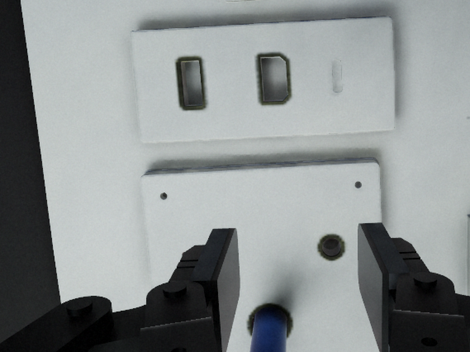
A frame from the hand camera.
Question: Under 3.6 in from my fingertips to the point at (58, 146)?
Answer: no

Question: sideways and vertical correction to aim the gripper at the point at (66, 45)? Round it. Answer in a sentence.
Answer: It needs 4 in left and 2 in up.

Question: The point at (95, 121) on the left side of the tool?
Answer: yes

Question: If the gripper moves 2.1 in in the direction it points, is it still short of the point at (95, 121), or not?
Answer: yes

Question: As seen by the hand camera, should the hand move up or down to line up on the point at (95, 121)? Answer in a sentence.
Answer: Go up.

